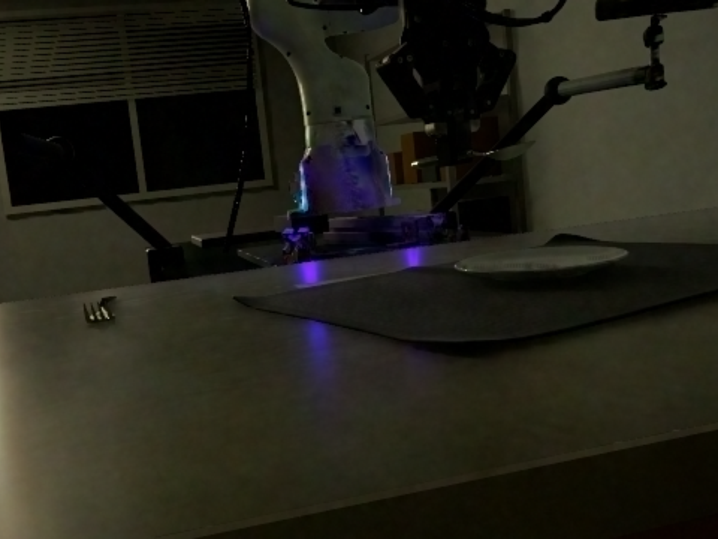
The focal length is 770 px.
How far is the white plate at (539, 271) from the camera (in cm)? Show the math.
True span ≈ 12.9 cm
Edge pixels: (455, 268), (622, 260)
Apparent span = √((622 - 455)² + (268 - 260)²) = 167 px
Distance = focal length × true span / apparent span = 770 × 12.9 / 167 = 59.5 cm
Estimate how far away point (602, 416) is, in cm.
30.0
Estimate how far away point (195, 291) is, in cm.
83.7
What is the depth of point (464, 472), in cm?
26.1
